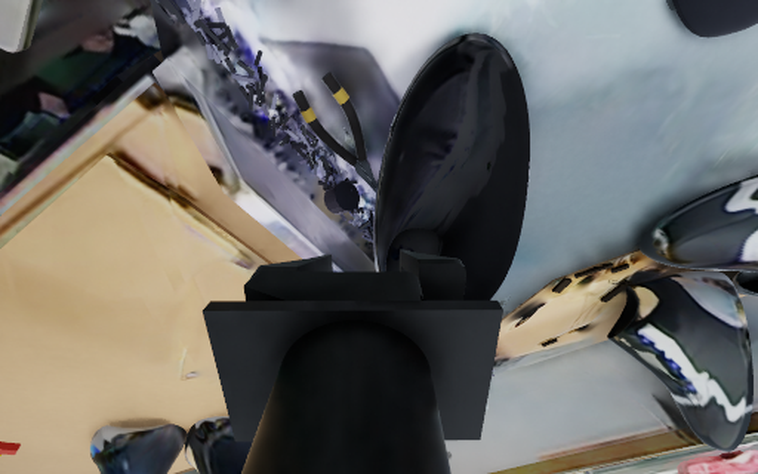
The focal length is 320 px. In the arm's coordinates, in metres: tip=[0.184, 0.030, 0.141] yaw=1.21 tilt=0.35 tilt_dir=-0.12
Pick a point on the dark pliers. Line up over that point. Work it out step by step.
Dark pliers: at (359, 162)
Going straight down, the gripper lands at: (359, 175)
Offset right in the image ≈ 0.000 m
Offset up in the image ≈ 0.013 m
Image right, in the arm's axes = (cos(yaw), sin(yaw)) = (cos(1.21), sin(1.21)) = (0.353, 0.936)
Image up, in the arm's axes = (-sin(yaw), cos(yaw)) = (-0.936, 0.353)
Move = offset right × image right + offset up × image up = 0.000 × (0.353, 0.936) + 0.013 × (-0.936, 0.353) = (-0.012, 0.005) m
Goal = tip + move = (0.184, 0.030) + (-0.012, 0.005) = (0.172, 0.035) m
Length of the move = √((-0.012)² + 0.005²) = 0.013 m
Already lined up (within 0.02 m)? 0.013 < 0.02, so yes
